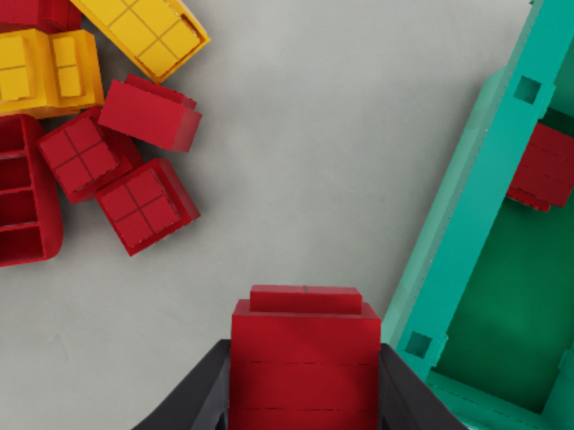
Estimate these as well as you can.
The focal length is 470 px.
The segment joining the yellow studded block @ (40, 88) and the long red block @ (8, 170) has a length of 5.0cm.
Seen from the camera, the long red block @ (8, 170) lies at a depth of 21.9cm.
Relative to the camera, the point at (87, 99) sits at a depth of 20.0cm.
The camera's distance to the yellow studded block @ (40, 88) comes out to 19.1cm.
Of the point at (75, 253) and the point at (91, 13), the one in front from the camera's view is the point at (91, 13).
